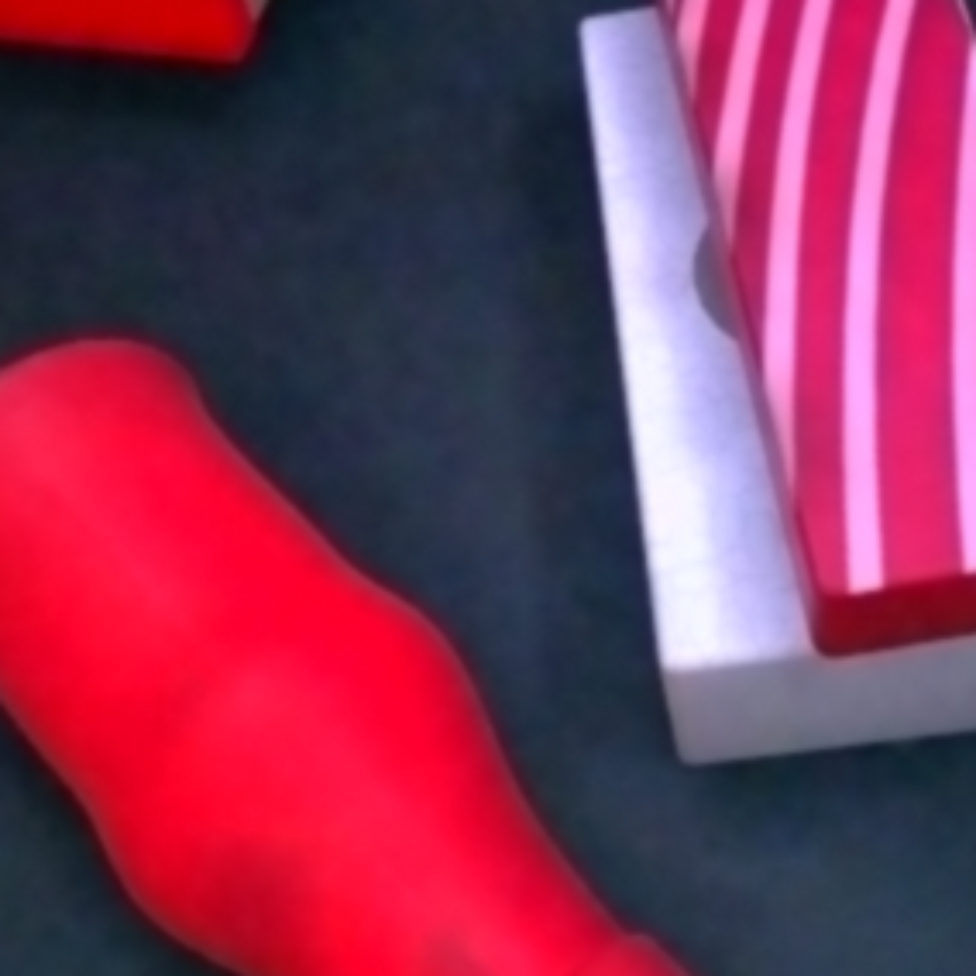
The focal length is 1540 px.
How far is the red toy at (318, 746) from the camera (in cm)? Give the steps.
True size ≈ 2.9 cm
Opposite edges: (145, 913), (438, 632)
Size in the image = √((438 - 145)² + (913 - 632)²) = 406 px
Distance = focal length × true size / size in the image = 1540 × 2.9 / 406 = 11.0 cm
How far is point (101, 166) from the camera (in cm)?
18.2
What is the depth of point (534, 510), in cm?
14.7
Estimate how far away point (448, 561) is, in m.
0.145
